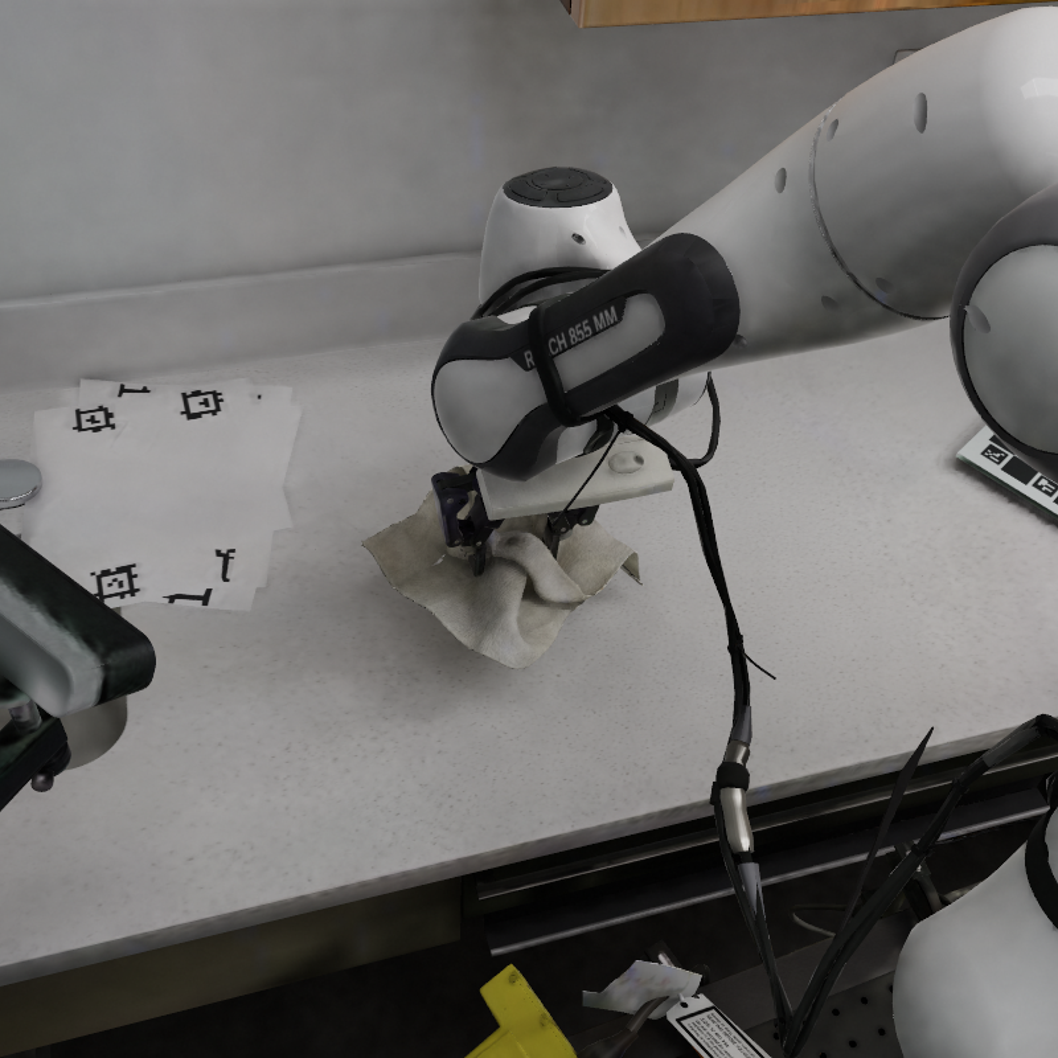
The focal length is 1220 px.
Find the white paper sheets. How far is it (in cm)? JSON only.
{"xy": [126, 529], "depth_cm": 111.9}
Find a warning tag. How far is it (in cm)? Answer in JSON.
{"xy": [710, 1033], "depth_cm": 85.2}
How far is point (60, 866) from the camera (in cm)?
89.0
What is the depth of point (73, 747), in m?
1.13
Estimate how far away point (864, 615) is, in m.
1.12
